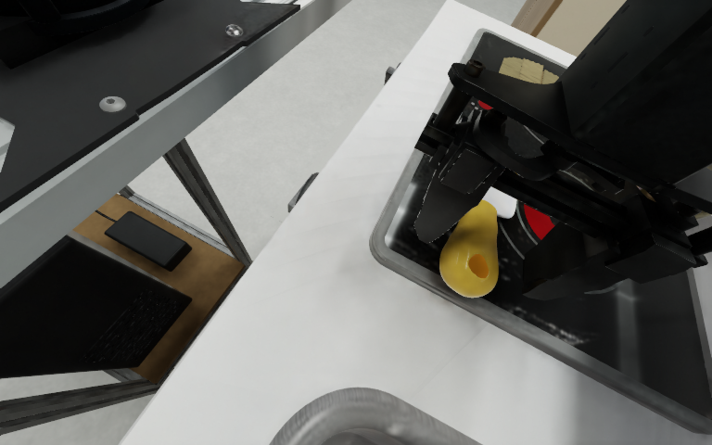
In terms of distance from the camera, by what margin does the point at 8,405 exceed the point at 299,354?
12.6 centimetres
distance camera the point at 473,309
12.7 centimetres
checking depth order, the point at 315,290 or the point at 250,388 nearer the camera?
The point at 250,388
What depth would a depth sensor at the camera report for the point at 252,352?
10.7 centimetres
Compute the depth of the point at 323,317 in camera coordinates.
11.7 centimetres
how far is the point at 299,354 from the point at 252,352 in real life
1.9 centimetres
